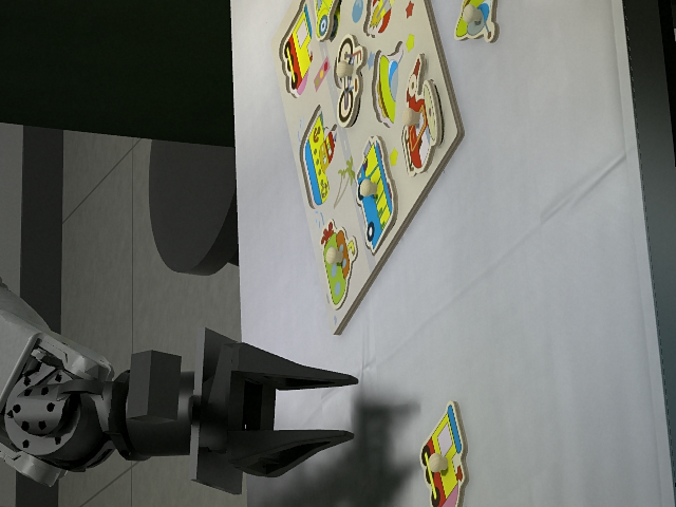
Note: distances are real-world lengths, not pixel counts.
Question: What distance separates the spot at (245, 373) from the spot at (160, 161)? A rough figure will do. Tell me briefly.
Answer: Around 1.5m, point to point.

Question: What's the as-the-crow-flies distance from the spot at (563, 465) to the spot at (282, 499)? A rough figure will do. Tell me briefly.
Answer: That's roughly 0.4m.

Question: Which is closer: the spot at (585, 473), the spot at (160, 161)? Tell me briefly.
Answer: I'd say the spot at (585, 473).

